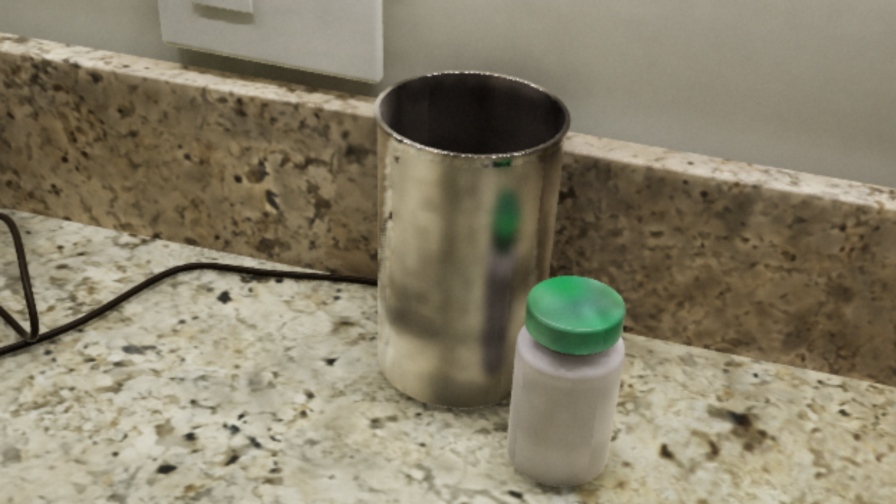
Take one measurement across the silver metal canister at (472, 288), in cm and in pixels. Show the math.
True span ≈ 16.1 cm
Edges: (472, 70), (472, 407)
Span in the image = 407 − 70 = 337 px
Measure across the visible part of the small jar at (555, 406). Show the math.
True span ≈ 4.6 cm
Edges: (511, 401), (614, 415)
Span in the image = √((614 − 511)² + (415 − 401)²) = 104 px
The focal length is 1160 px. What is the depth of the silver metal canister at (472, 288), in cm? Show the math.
Depth = focal length × true span ÷ span in the image = 1160 × 16.1 ÷ 337 = 55.4 cm
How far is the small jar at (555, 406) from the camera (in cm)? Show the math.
Depth = focal length × true span ÷ span in the image = 1160 × 4.6 ÷ 104 = 51.3 cm
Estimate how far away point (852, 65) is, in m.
0.536
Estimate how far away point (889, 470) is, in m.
0.553
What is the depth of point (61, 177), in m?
0.664
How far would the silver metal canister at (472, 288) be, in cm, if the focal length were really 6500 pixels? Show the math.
Depth = focal length × true span ÷ span in the image = 6500 × 16.1 ÷ 337 = 310.5 cm
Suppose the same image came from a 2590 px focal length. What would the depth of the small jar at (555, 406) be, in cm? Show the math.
Depth = focal length × true span ÷ span in the image = 2590 × 4.6 ÷ 104 = 114.6 cm
